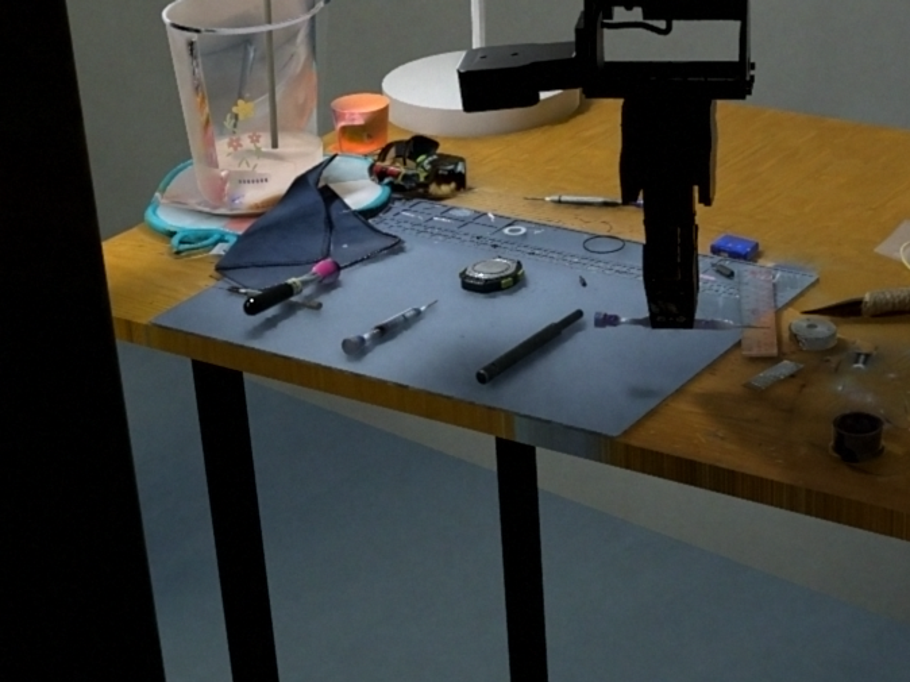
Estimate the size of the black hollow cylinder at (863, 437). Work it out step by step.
Real span ≈ 2.9 cm
Opposite edges: (833, 437), (882, 437)
Apparent span = 882 - 833 = 49 px
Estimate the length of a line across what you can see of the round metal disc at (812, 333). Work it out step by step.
Real span ≈ 3.2 cm
Opposite edges: (788, 333), (836, 333)
Apparent span = 836 - 788 = 48 px
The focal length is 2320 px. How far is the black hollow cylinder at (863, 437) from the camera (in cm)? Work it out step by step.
Depth = focal length * real span / apparent span = 2320 * 2.9 / 49 = 137.3 cm
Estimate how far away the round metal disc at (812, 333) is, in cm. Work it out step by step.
Depth = focal length * real span / apparent span = 2320 * 3.2 / 48 = 154.7 cm
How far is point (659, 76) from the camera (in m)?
1.425
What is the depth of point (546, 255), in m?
1.693
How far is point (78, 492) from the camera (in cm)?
123.9
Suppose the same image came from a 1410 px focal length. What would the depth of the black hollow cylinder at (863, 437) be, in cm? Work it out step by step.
Depth = focal length * real span / apparent span = 1410 * 2.9 / 49 = 83.4 cm
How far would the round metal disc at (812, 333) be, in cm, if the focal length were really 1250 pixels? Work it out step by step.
Depth = focal length * real span / apparent span = 1250 * 3.2 / 48 = 83.3 cm
